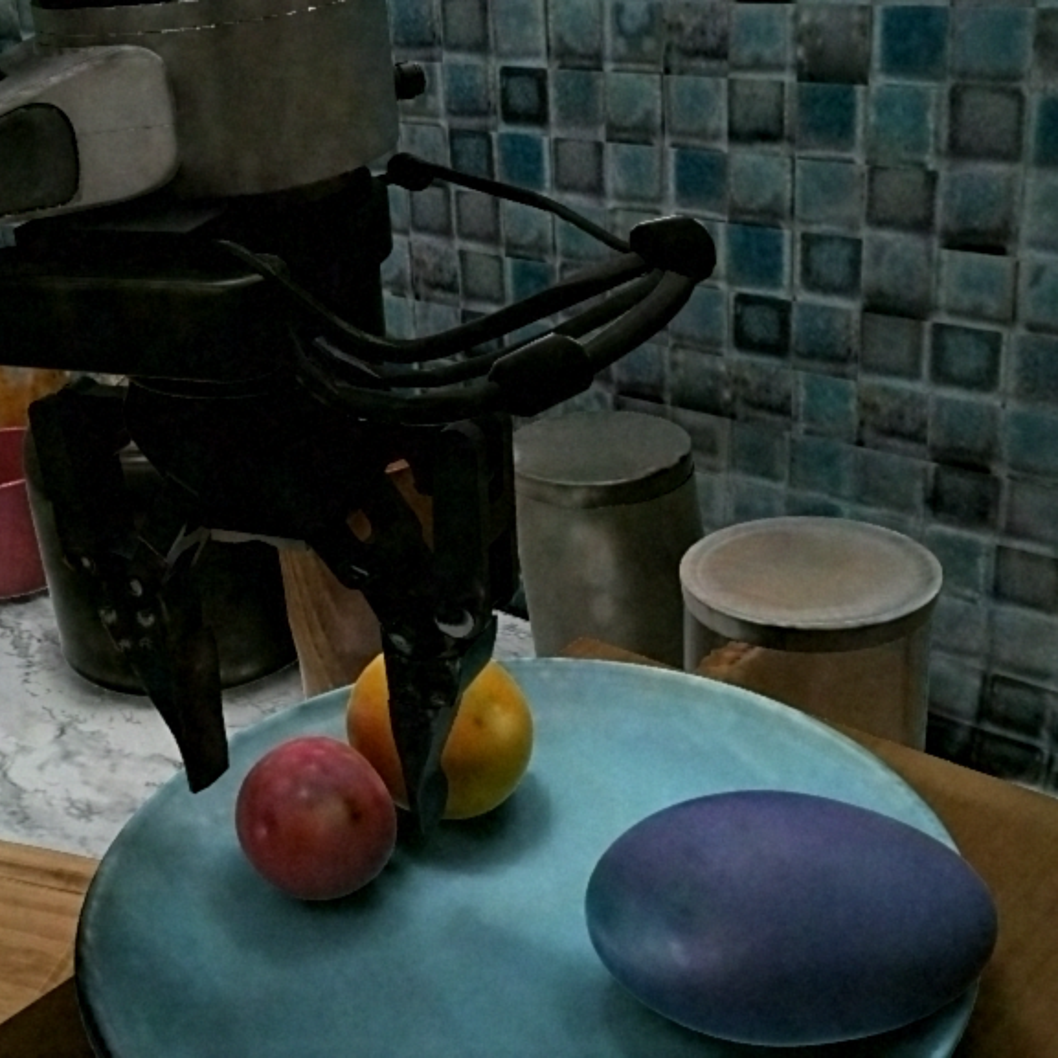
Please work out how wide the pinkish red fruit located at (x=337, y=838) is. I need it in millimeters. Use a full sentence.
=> A gripper closing on the pinkish red fruit located at (x=337, y=838) needs an opening of about 48 millimetres.
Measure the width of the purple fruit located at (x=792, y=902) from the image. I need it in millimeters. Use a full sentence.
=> The real-world width of the purple fruit located at (x=792, y=902) is close to 67 millimetres.
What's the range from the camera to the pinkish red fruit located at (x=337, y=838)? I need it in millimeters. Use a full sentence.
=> The distance between the lens and the pinkish red fruit located at (x=337, y=838) is 486 millimetres.
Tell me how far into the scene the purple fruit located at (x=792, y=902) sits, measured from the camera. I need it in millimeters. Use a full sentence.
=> The purple fruit located at (x=792, y=902) appears at a camera distance of 409 millimetres.
